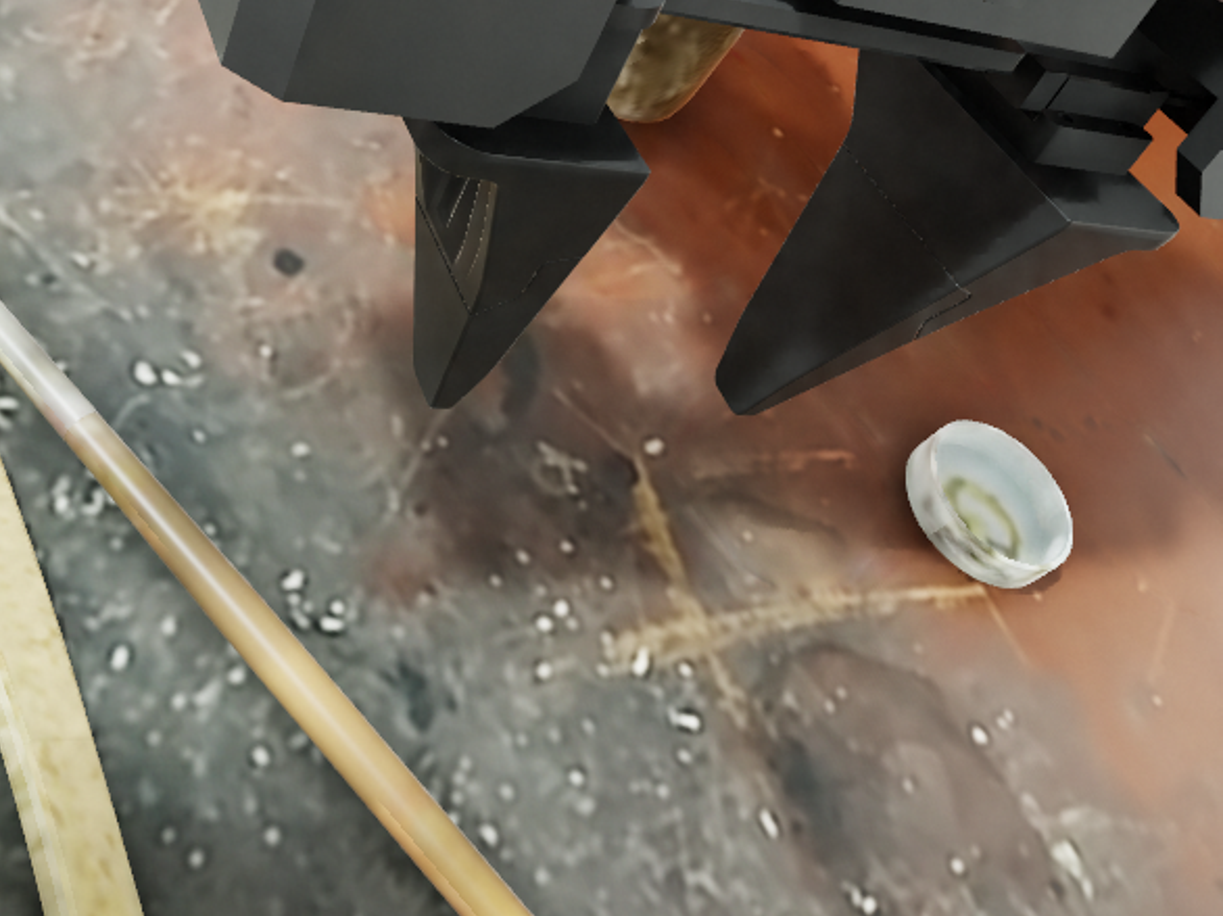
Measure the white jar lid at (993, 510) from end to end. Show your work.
True span ≈ 3.9 cm
Opposite edges: (933, 434), (1043, 575)
Span in the image = sqrt((1043 - 933)^2 + (575 - 434)^2) = 179 px
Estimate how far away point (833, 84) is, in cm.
41.8
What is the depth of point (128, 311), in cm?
26.7
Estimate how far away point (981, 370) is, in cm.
36.4
